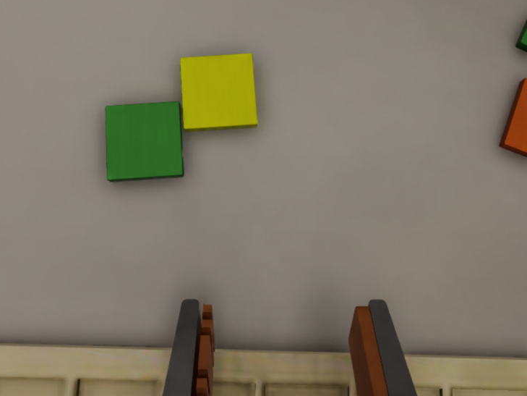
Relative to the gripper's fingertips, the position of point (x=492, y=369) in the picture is lower.
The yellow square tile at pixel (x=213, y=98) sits 81 mm from the gripper's fingertips.
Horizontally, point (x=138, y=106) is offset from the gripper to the left.
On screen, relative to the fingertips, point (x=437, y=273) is higher.
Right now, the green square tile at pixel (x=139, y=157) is 76 mm from the gripper tips.
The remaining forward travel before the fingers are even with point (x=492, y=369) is 11 mm.
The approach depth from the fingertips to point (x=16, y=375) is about 9 mm.
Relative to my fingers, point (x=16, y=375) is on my left.
